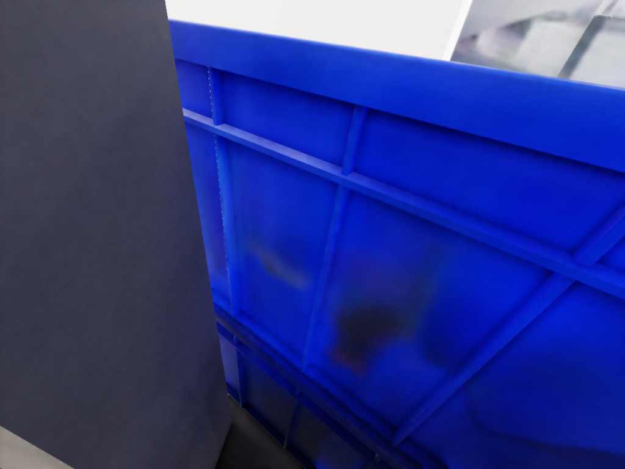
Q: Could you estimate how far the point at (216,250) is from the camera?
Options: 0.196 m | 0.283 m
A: 0.283 m
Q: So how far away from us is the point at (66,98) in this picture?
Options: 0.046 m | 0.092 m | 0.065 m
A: 0.092 m
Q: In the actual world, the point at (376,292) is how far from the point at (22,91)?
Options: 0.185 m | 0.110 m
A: 0.185 m
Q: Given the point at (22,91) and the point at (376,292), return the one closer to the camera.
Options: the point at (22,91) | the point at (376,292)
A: the point at (22,91)
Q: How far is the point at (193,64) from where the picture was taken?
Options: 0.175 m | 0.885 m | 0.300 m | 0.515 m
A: 0.175 m
